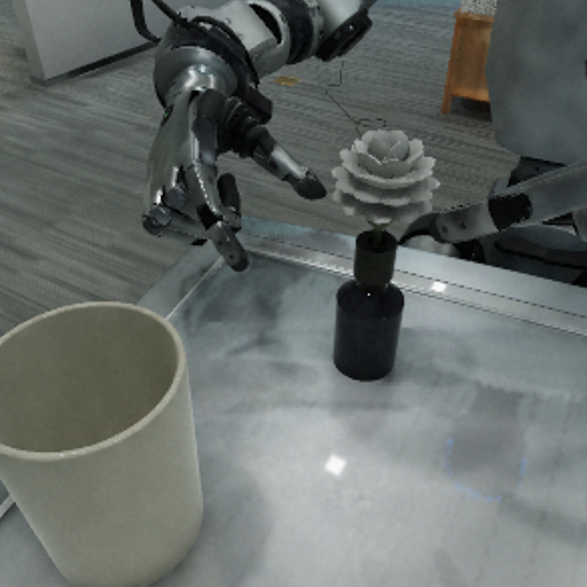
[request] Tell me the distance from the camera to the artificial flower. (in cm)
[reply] 28.3cm from the camera.
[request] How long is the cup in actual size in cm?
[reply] I'd say 13.1cm.
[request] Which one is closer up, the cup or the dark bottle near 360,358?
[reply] Looks like the cup.
